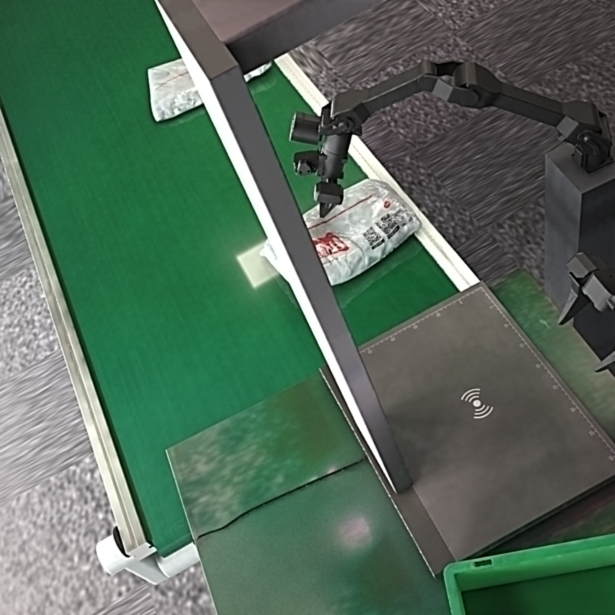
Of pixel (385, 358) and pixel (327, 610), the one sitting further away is pixel (385, 358).
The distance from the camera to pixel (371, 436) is 104 cm.
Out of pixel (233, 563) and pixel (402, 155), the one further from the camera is pixel (402, 155).
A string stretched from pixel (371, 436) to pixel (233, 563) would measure 42 cm.
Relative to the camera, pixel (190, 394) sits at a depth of 160 cm.
